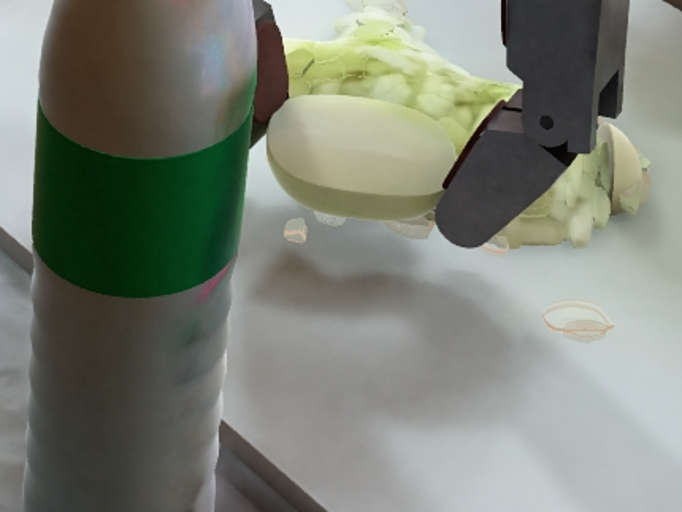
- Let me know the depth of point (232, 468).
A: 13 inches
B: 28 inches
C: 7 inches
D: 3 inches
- B
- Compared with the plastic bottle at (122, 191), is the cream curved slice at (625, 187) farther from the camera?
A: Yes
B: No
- A
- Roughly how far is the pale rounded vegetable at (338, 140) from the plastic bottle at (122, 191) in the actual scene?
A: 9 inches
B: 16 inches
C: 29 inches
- A
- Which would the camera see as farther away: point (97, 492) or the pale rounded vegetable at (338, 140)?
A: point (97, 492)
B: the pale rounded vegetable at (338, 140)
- B
